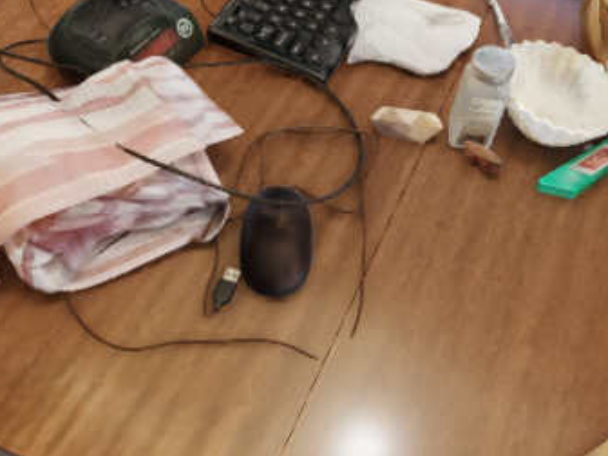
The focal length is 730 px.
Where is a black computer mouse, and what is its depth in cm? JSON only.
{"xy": [274, 241], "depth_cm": 61.9}
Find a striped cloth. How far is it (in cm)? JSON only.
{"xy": [80, 185], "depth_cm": 55.5}
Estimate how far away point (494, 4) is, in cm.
87.1
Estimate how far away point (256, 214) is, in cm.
63.6
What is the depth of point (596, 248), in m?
0.704
